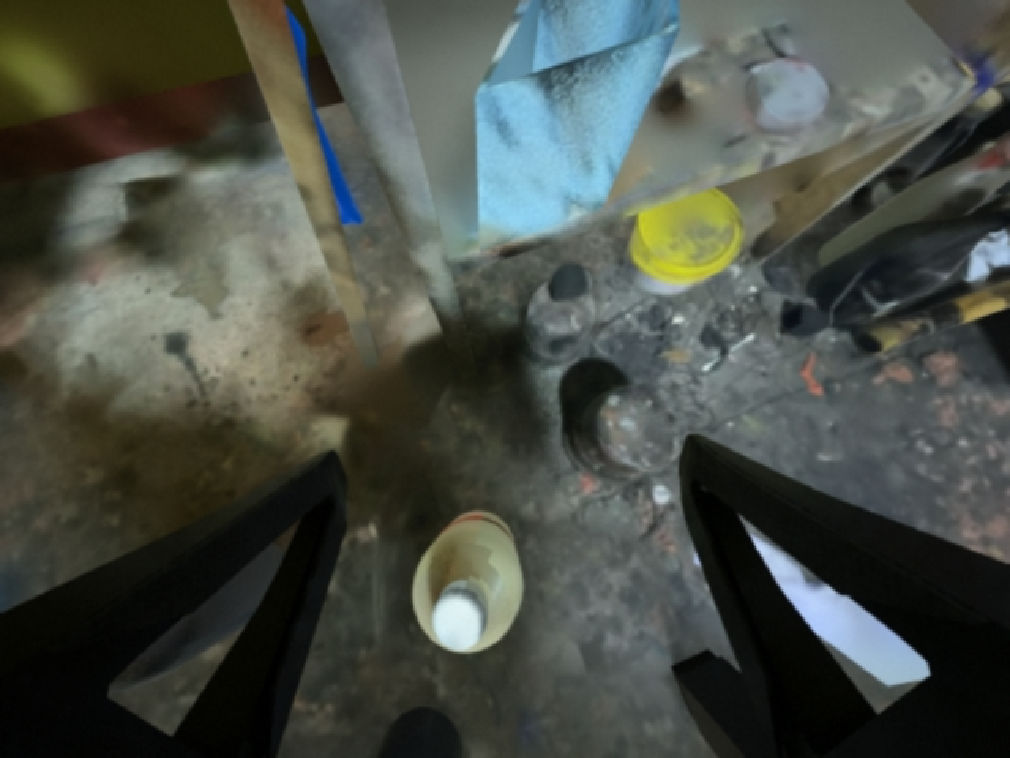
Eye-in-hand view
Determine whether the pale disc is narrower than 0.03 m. No.
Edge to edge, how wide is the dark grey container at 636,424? 0.105 m.
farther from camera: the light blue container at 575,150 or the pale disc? The pale disc.
